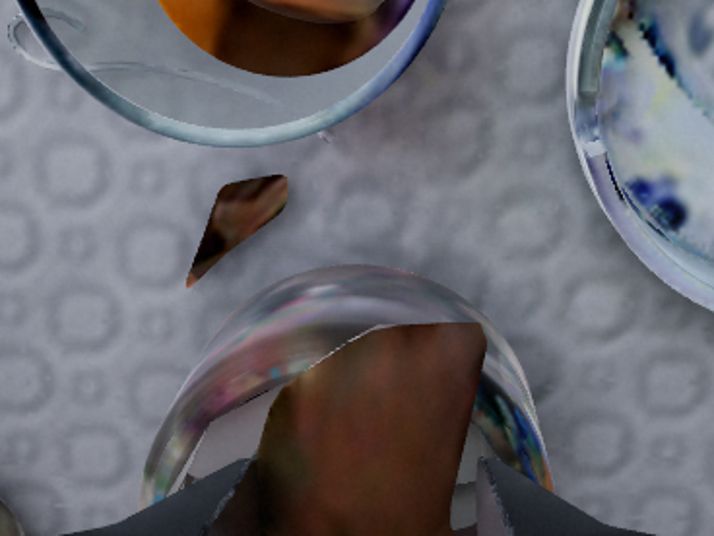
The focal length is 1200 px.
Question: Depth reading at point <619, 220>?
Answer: Roughly 8.4 inches.

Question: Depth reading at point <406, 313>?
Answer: Roughly 8.5 inches.

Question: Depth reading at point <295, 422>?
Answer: Roughly 4.3 inches.

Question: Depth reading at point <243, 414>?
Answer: Roughly 7.7 inches.

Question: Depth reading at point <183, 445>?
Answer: Roughly 8.0 inches.

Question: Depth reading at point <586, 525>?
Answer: Roughly 3.4 inches.

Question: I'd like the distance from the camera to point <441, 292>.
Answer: 9.4 inches, roughly.

